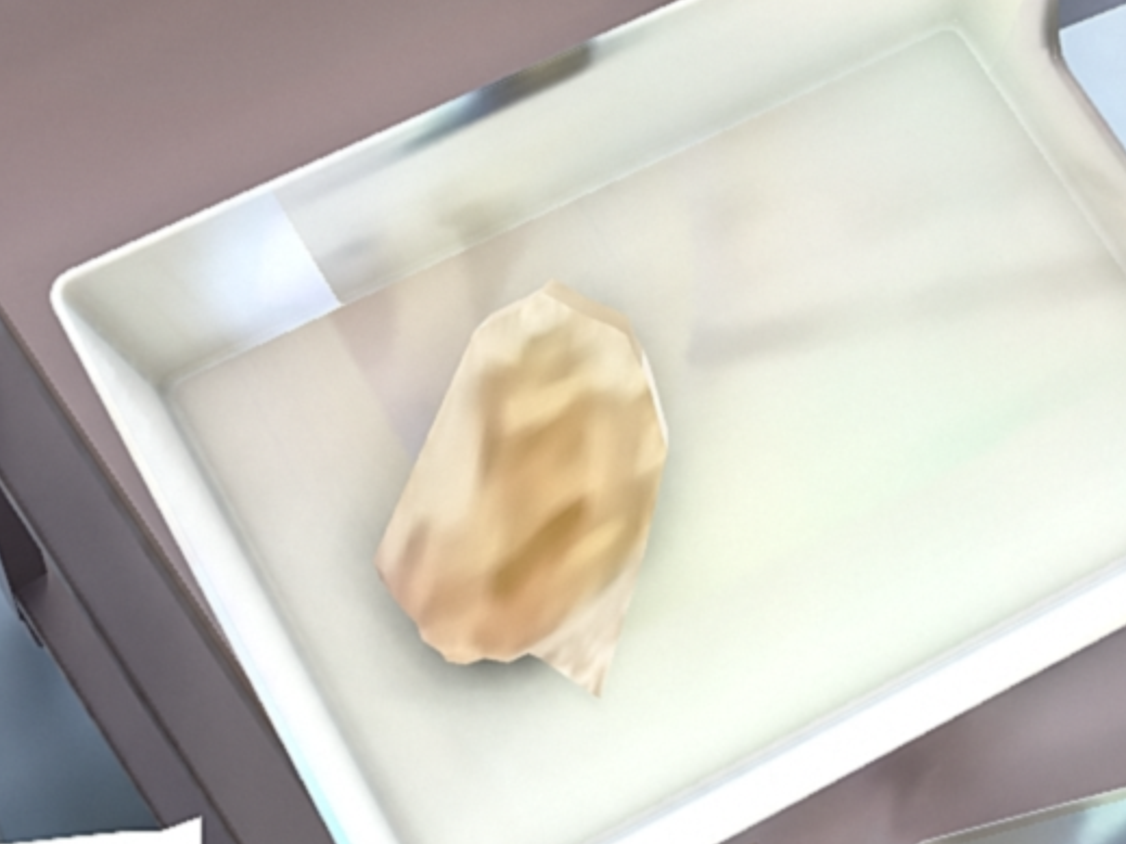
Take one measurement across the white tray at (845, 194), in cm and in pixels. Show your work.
Actual size ≈ 25.0 cm
Edge pixels: (570, 48), (930, 729)
Size in the image = √((930 - 570)² + (729 - 48)²) = 770 px
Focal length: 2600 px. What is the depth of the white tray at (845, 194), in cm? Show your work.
Depth = focal length × actual size / size in the image = 2600 × 25.0 / 770 = 84.4 cm
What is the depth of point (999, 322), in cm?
87.9
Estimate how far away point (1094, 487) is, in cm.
85.8
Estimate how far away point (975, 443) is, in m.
0.86
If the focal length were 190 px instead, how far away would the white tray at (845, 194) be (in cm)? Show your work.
Depth = focal length × actual size / size in the image = 190 × 25.0 / 770 = 6.2 cm
